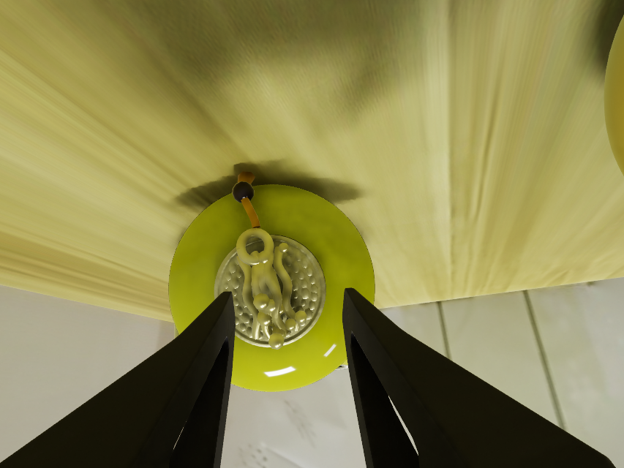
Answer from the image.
1. Depth estimate for point x=622, y=49, please.
9.0 cm.
2. Quick one: depth of point x=385, y=355?
7.5 cm.
3. Need depth of point x=438, y=368 from the camera.
6.7 cm.
4. What is the true 3D distance from point x=617, y=126 to point x=262, y=346?
14.0 cm.
5. Quick one: depth of point x=262, y=346?
15.3 cm.
6. Estimate how far from the lens point x=617, y=126 is.
9.5 cm.
7. Distance, point x=322, y=333 to point x=385, y=355?
8.4 cm.
